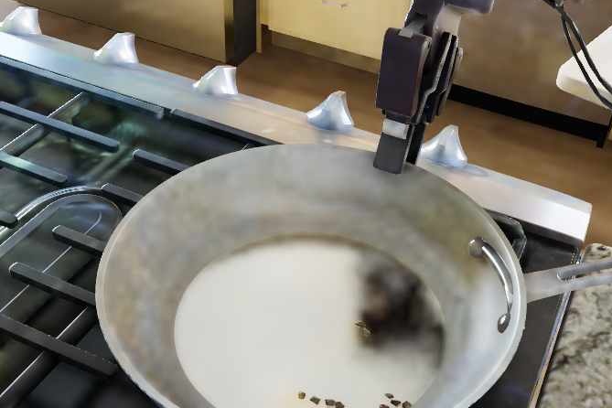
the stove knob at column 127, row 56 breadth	4 centimeters
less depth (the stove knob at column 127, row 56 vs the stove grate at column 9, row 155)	The stove grate
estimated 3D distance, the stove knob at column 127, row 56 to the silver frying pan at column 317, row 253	37 centimeters
